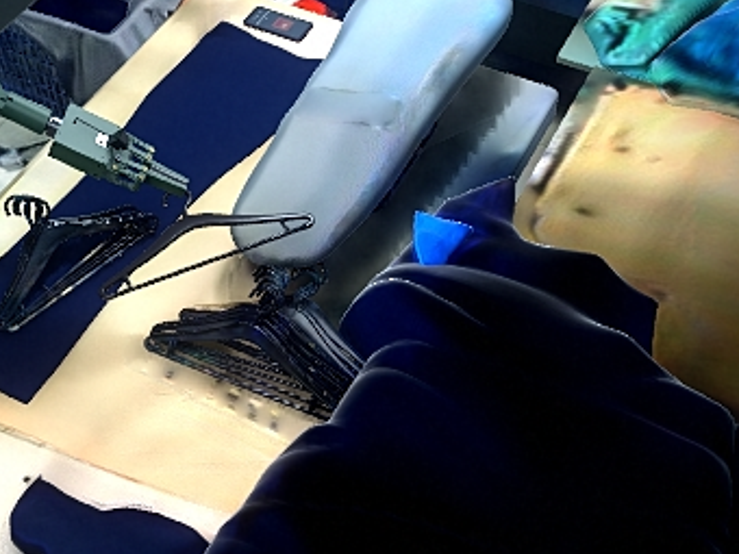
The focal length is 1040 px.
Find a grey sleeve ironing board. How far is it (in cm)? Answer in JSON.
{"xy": [416, 59], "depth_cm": 200.4}
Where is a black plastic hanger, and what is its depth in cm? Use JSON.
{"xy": [205, 220], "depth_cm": 171.3}
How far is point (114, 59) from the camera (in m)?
2.98
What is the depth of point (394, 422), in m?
1.59
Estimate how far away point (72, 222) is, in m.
1.94
